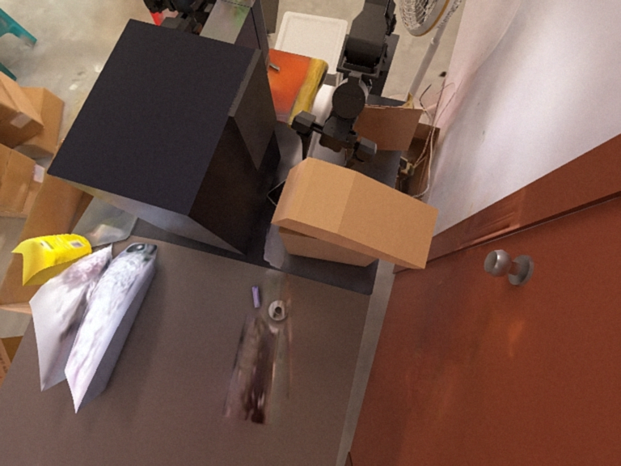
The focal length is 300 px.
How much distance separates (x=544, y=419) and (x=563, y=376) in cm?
6.4

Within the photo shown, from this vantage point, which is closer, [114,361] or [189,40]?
[189,40]

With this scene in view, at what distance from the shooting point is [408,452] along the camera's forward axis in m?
0.745

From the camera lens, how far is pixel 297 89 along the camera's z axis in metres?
0.762

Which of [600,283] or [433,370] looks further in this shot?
[433,370]

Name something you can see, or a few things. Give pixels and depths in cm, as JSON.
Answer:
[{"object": "cardboard boxes", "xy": [346, 212], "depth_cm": 47.0}, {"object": "black boxy machine", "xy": [145, 143], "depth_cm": 44.4}, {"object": "carton", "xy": [44, 148], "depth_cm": 156.7}, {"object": "fan", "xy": [437, 19], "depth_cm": 89.0}]

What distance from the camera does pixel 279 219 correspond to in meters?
0.499

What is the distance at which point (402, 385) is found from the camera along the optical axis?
925 millimetres

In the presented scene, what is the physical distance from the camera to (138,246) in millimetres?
779

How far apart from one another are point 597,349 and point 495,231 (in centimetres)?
31.9

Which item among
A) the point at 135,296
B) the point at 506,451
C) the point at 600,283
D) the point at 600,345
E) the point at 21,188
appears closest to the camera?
the point at 600,345

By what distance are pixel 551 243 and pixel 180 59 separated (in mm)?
669

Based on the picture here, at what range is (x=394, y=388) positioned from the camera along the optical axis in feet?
3.211

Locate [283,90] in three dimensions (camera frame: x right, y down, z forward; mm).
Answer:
(-70, -367, 762)

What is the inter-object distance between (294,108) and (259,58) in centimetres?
27.1

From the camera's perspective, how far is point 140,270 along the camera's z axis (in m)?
0.733

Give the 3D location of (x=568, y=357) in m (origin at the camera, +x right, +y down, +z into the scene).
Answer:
(0.337, 0.163, 0.388)

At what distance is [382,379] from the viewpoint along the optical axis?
1.140 metres
